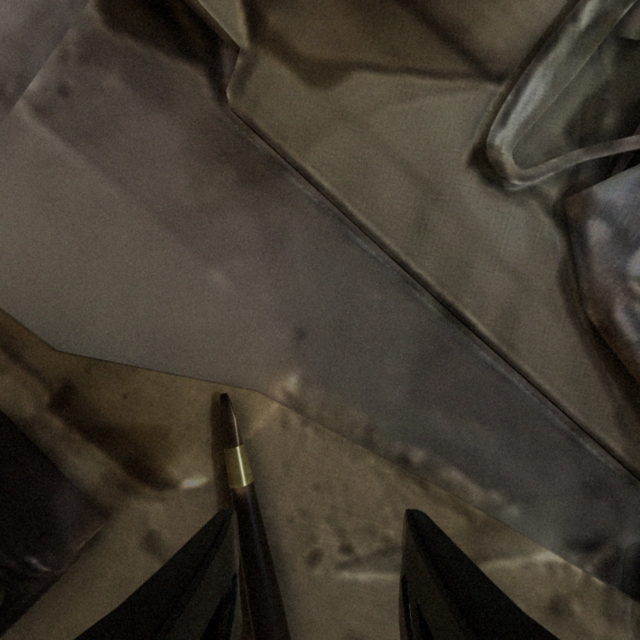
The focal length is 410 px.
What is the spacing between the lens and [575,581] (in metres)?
0.164

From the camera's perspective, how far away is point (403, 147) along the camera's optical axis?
0.163 meters

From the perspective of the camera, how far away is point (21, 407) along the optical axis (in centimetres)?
17.4

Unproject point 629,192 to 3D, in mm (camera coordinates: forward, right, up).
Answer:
(146, 110, 45)

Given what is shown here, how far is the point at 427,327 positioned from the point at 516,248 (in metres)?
0.046

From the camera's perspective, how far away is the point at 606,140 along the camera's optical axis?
159 mm

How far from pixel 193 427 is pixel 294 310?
0.211 ft

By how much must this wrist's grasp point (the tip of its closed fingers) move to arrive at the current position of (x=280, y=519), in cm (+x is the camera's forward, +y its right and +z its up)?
(8.1, -1.6, -3.6)

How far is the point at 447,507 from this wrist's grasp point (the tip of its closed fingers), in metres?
0.099

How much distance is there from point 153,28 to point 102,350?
0.447 feet

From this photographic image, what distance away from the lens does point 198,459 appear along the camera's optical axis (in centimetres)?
17.0

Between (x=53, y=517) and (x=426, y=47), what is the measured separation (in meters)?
0.230

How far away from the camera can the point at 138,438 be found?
172 millimetres

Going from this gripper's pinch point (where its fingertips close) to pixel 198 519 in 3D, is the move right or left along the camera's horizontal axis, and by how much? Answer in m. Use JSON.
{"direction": "left", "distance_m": 0.050}

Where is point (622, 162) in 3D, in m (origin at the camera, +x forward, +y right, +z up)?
(0.154, 0.113, 0.059)

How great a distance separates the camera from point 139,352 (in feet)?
0.572

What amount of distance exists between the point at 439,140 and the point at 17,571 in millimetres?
220

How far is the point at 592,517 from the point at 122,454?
0.194m

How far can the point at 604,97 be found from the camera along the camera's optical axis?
6.26 inches

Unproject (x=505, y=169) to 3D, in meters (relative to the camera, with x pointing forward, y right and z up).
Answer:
(0.157, 0.071, 0.057)

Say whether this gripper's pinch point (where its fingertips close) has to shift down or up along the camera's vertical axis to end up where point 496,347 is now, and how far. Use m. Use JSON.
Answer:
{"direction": "up", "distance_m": 0.035}

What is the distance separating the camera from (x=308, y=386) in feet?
0.561
